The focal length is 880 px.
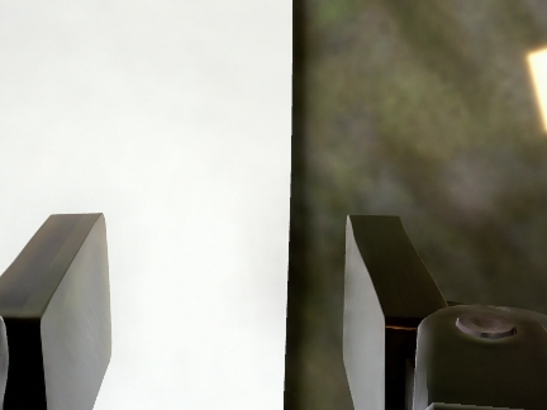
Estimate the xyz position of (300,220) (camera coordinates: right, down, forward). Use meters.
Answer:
(0.005, 0.003, 0.149)

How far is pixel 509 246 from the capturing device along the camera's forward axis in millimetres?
147

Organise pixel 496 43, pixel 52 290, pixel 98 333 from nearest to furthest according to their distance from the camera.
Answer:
pixel 52 290 < pixel 98 333 < pixel 496 43

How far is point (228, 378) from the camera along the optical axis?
14.9 centimetres

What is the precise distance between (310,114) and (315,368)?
0.142 ft

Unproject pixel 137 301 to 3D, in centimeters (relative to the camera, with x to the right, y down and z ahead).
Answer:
(-2.3, 1.6, 14.9)

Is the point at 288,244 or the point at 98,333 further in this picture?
the point at 288,244

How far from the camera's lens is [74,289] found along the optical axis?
9.8cm

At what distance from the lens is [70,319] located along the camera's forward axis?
3.77 inches

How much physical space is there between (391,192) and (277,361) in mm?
34

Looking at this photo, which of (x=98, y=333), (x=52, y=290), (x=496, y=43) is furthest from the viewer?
(x=496, y=43)

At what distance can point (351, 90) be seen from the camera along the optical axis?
0.484 ft

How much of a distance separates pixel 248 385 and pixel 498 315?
0.254 ft

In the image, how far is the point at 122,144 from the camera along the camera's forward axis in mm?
148

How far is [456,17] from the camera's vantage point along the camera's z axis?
146 mm

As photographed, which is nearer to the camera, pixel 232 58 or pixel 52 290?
pixel 52 290

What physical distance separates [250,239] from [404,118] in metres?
0.033

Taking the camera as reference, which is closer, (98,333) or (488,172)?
(98,333)

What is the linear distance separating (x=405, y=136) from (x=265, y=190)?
25 mm

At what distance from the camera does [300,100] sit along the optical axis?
5.83 inches

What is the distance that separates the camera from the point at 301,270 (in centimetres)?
15.0

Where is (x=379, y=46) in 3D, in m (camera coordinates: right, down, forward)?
(0.017, -0.026, 0.147)
